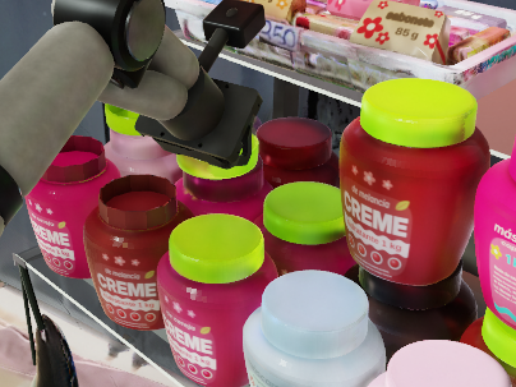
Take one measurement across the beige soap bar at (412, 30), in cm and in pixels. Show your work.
Actual size ≈ 8.6 cm
Edges: (361, 18), (449, 39)
Size in the image = √((449 - 361)² + (39 - 18)²) = 90 px
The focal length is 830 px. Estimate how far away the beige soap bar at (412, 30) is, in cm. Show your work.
Depth = focal length × actual size / size in the image = 830 × 8.6 / 90 = 79.3 cm
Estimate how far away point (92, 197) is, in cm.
90.5
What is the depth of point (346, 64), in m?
0.836
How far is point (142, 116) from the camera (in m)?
0.737
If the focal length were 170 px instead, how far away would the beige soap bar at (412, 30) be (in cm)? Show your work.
Depth = focal length × actual size / size in the image = 170 × 8.6 / 90 = 16.2 cm
